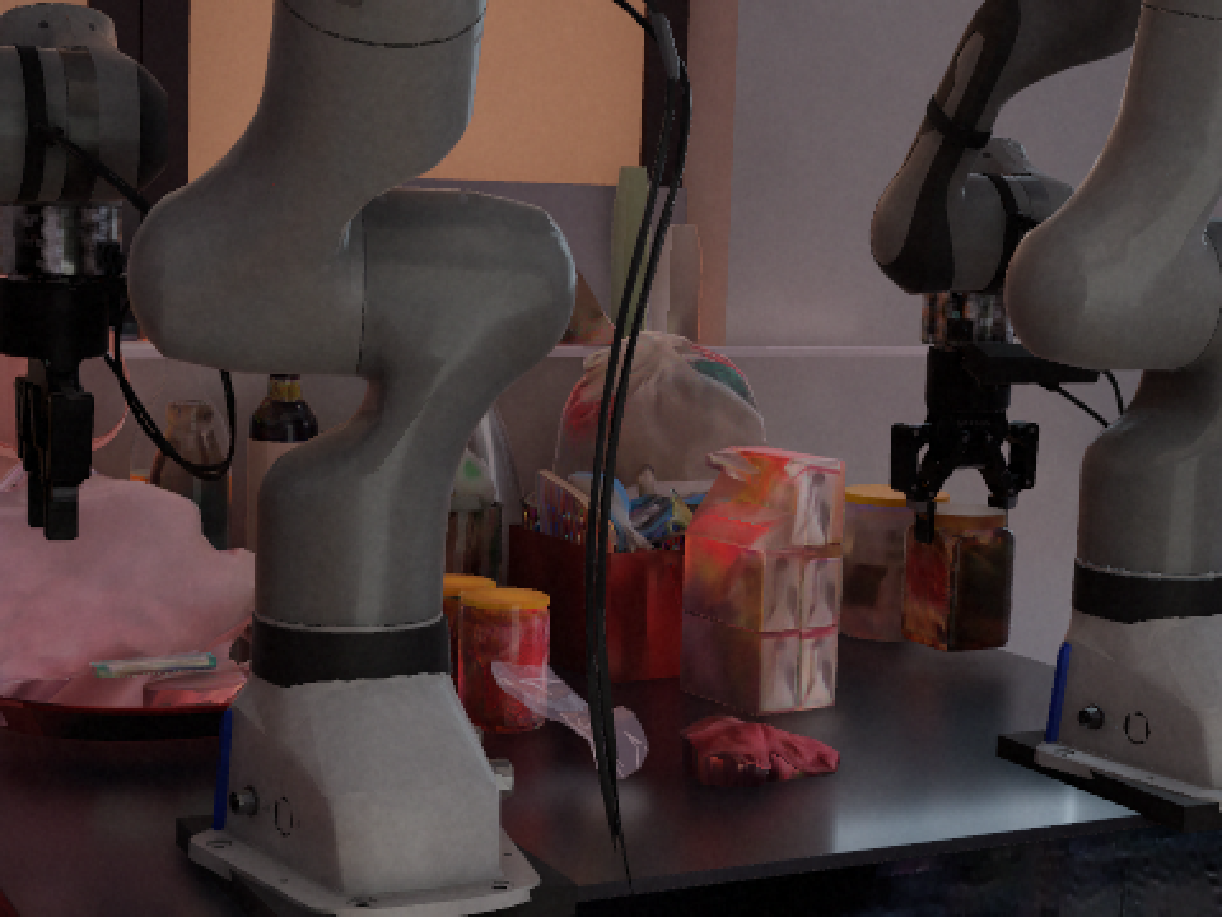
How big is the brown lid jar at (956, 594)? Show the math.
Actual size ≈ 10.7 cm
Edge pixels: (954, 652), (960, 529)
Size in pixels = sqrt((960 - 954)^2 + (652 - 529)^2) = 123 px
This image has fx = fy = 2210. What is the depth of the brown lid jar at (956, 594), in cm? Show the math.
Distance = focal length * actual size / size in pixels = 2210 * 10.7 / 123 = 192.3 cm
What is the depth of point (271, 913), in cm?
117.4
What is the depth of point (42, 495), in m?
1.542
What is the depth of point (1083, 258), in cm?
147.9
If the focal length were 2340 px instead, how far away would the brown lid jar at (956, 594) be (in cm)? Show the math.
Distance = focal length * actual size / size in pixels = 2340 * 10.7 / 123 = 203.6 cm
